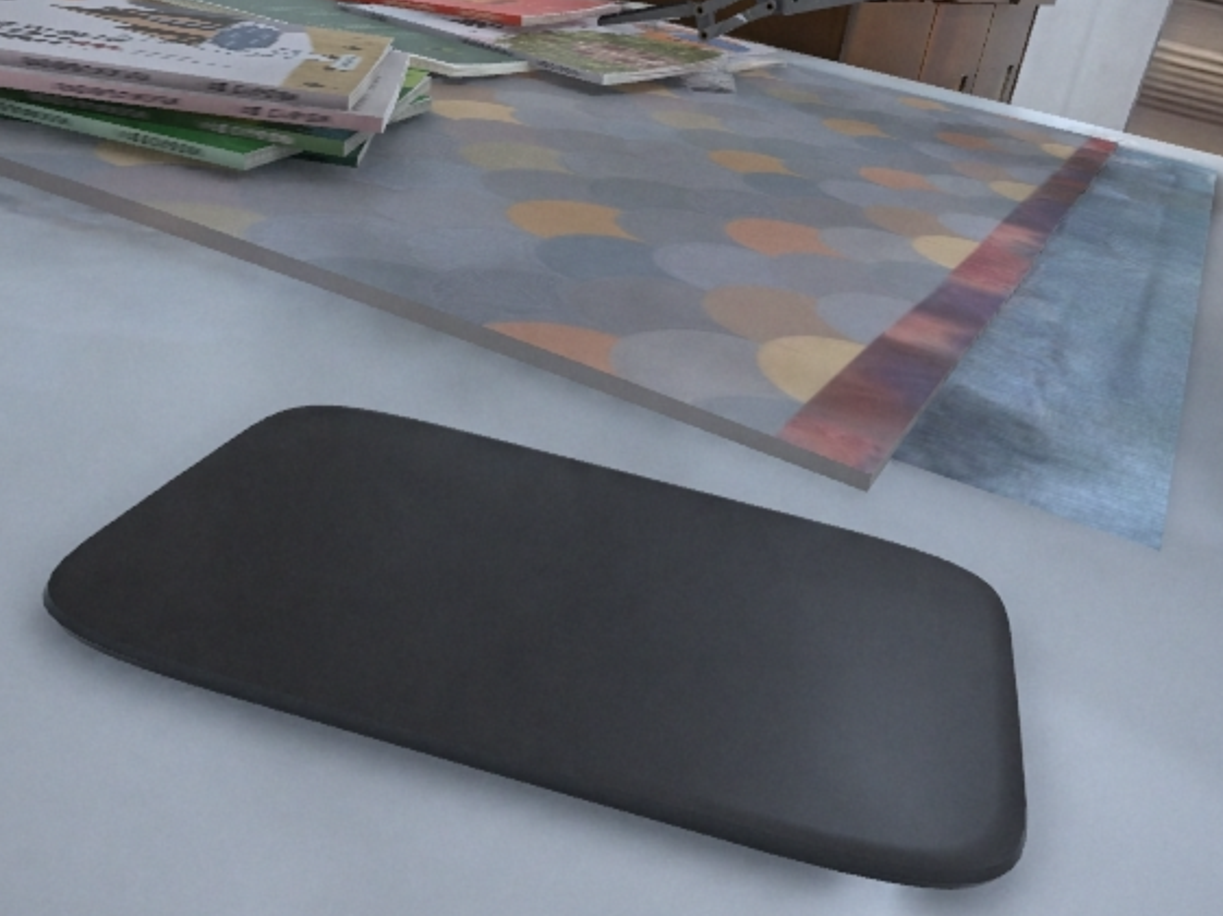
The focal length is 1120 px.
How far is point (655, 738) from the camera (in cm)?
17.6
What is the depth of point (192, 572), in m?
0.194
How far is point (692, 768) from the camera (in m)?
0.172
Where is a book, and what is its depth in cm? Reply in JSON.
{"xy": [112, 127], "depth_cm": 40.4}
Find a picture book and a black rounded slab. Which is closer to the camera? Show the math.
Picture book: at (596, 51), depth ≈ 76.5 cm
Black rounded slab: at (866, 709), depth ≈ 19.2 cm
Comparison: 19.2 < 76.5
Closer to the camera: black rounded slab
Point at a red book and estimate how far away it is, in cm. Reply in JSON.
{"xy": [487, 3], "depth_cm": 83.3}
